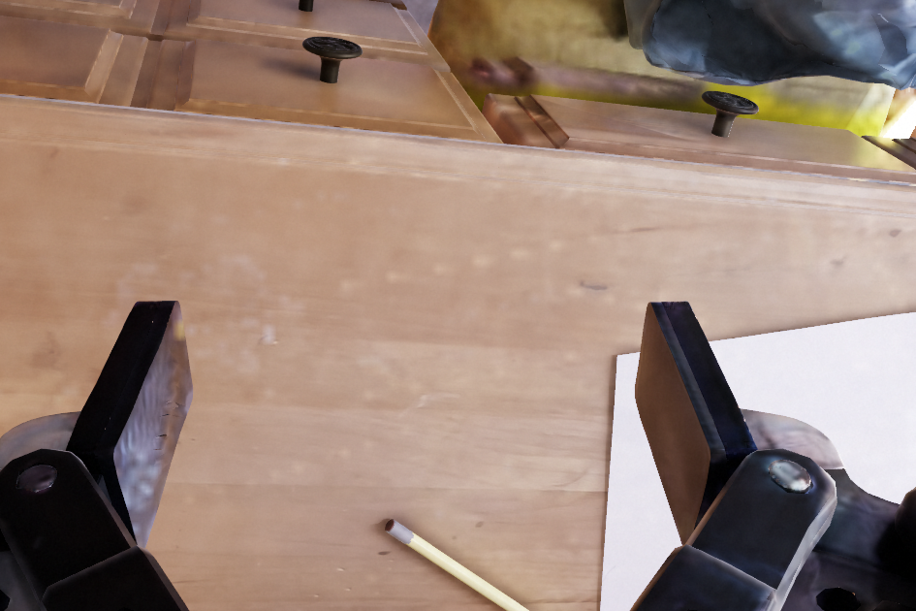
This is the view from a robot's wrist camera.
**Question:** Distance from the jaw tips to the yellow pencil along the approach axis? Report lengths in cm.
**Answer:** Something like 20.4 centimeters.

**Question:** To center the yellow pencil on the gripper's axis, what sideways and vertical motion is required? Report lengths in cm.
**Answer:** Go 3.7 centimeters to the right and 33.1 centimeters down.

**Question:** In the left-right direction, how far is the spot at (716, 123) from the fingers? Report lengths in cm.
**Answer:** Roughly 16.5 centimeters to the right.

**Question:** Estimate how much forward motion is left before the fingertips draw even with the spot at (52, 54). Report lengths in cm.
**Answer:** 29.3 centimeters from the fingertips.

**Question:** State whether the spot at (52, 54) appears left or right of the gripper.
**Answer:** It's left for the spot at (52, 54).

**Question:** how far r the fingers from the spot at (807, 32)
Report lengths in cm.
**Answer:** About 40.3 centimeters from the spot at (807, 32).

**Question:** How far forward along the approach axis does the spot at (716, 123) sit relative to the gripper's fingertips? Report lengths in cm.
**Answer:** The spot at (716, 123) is 33.1 centimeters ahead.

